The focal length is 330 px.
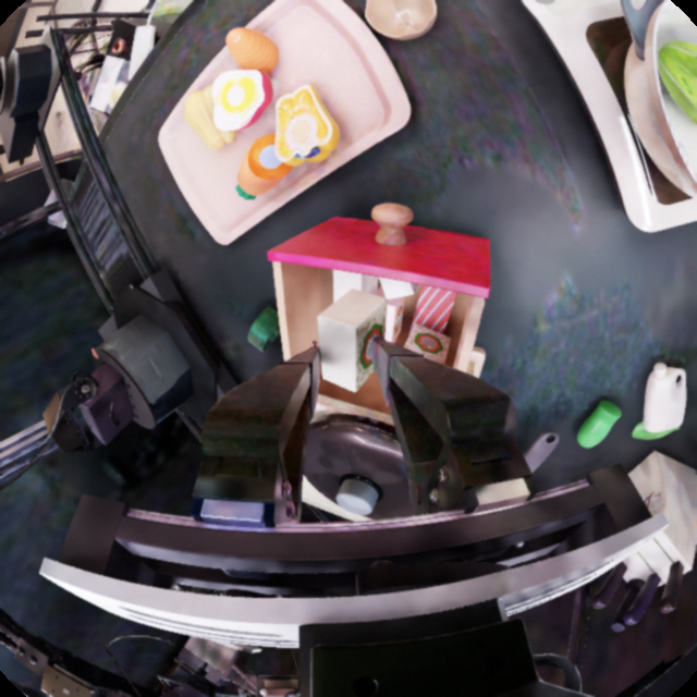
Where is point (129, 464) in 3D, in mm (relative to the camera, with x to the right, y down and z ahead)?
(-383, 202, 457)

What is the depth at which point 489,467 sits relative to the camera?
2.77 inches

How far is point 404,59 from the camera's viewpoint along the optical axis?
0.507ft

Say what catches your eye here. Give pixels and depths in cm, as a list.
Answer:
- white plastic container [660, 391]: 17.7 cm
- orange yellow toy food [300, 122]: 18.4 cm
- small orange food [258, 57]: 16.2 cm
- small white box [340, 367]: 14.6 cm

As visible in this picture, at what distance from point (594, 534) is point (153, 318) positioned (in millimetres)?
425

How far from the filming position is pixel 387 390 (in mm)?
130

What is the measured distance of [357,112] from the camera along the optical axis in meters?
0.186

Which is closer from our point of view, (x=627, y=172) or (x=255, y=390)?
(x=255, y=390)

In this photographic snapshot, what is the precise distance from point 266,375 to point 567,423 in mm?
287

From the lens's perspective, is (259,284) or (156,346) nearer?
(259,284)

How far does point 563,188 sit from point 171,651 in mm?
842

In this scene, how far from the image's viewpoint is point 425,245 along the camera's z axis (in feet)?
0.578

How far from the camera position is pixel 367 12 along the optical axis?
0.124 metres

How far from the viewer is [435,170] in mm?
194

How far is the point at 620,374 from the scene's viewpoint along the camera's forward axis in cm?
21.0

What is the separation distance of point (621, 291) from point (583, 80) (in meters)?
0.149

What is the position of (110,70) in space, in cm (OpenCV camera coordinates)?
(-47.9, -56.0, 35.8)

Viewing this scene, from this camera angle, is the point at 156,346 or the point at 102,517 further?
the point at 156,346
